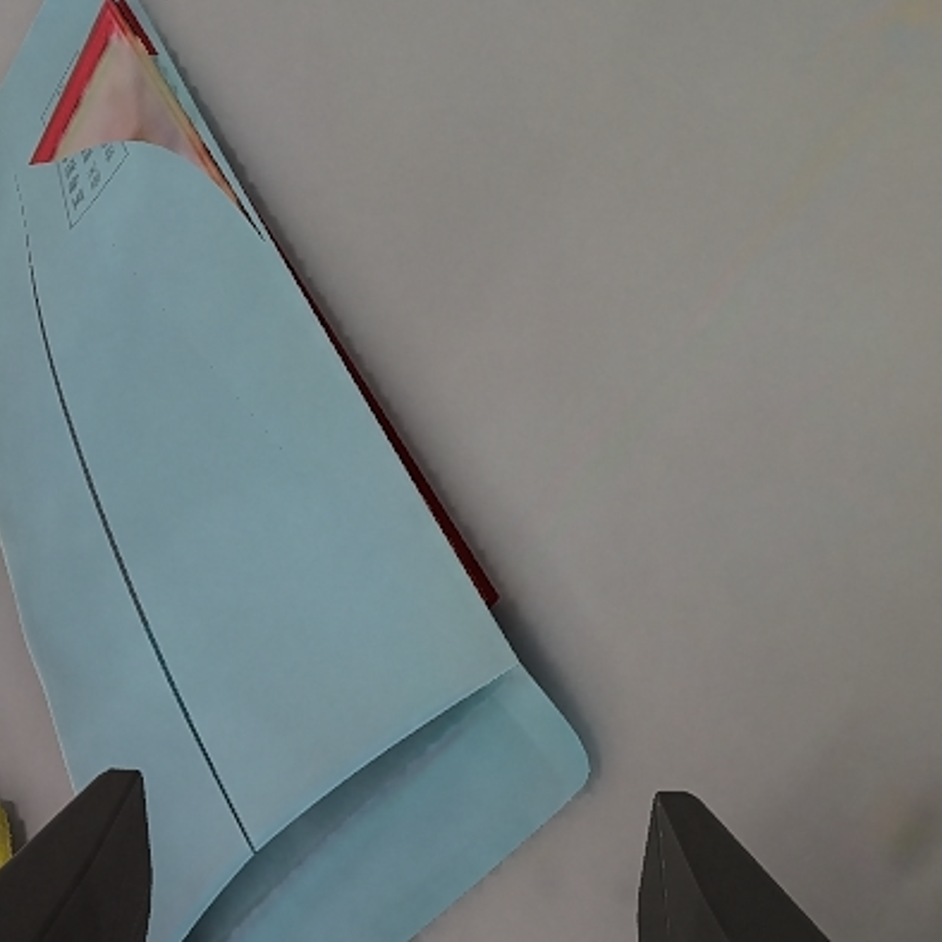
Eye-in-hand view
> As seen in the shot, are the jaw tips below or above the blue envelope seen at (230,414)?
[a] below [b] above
[a] below
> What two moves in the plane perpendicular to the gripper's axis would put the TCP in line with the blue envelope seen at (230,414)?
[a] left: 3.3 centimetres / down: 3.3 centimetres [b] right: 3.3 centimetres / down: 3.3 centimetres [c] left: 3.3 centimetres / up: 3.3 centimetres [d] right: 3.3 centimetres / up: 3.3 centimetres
[a] left: 3.3 centimetres / down: 3.3 centimetres
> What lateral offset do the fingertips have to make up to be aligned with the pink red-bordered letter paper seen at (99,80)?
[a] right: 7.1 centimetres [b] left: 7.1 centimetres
[b] left: 7.1 centimetres
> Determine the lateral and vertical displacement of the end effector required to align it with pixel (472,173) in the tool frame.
right: 0.9 centimetres / up: 1.2 centimetres
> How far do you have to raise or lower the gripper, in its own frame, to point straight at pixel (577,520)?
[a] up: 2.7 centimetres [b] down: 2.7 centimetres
[b] down: 2.7 centimetres
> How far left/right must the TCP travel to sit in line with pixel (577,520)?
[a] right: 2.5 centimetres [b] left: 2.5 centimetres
[a] right: 2.5 centimetres
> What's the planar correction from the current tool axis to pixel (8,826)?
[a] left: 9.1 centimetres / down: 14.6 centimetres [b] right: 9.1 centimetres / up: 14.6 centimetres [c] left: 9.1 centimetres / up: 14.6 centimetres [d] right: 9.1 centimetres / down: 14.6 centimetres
[a] left: 9.1 centimetres / down: 14.6 centimetres
